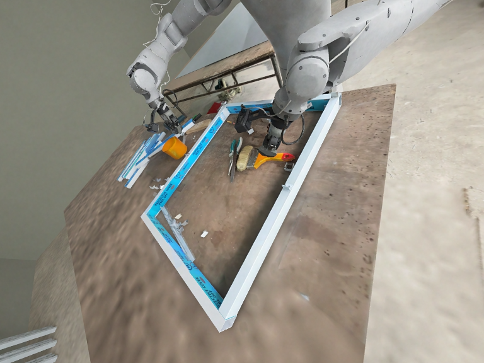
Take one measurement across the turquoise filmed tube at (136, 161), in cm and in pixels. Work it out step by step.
Actual span ≈ 42.1 cm
Endpoints: (126, 178), (156, 133)
Span in the image = √((156 − 126)² + (178 − 133)²) = 54 px
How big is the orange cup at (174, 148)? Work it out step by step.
Actual span ≈ 10.9 cm
Endpoints: (169, 155), (181, 141)
Span in the image = √((181 − 169)² + (155 − 141)²) = 18 px
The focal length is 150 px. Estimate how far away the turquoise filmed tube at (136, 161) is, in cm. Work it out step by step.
Depth = focal length × actual span / span in the image = 150 × 42.1 / 54 = 116.9 cm
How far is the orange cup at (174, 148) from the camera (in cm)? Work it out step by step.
Depth = focal length × actual span / span in the image = 150 × 10.9 / 18 = 90.8 cm
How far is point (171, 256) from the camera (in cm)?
49.0
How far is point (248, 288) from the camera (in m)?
0.376
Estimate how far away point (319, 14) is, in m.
0.486
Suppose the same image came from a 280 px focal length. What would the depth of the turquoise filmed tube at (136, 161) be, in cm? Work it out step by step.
Depth = focal length × actual span / span in the image = 280 × 42.1 / 54 = 218.3 cm
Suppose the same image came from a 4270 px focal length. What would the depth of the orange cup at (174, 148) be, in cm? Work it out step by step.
Depth = focal length × actual span / span in the image = 4270 × 10.9 / 18 = 2585.7 cm
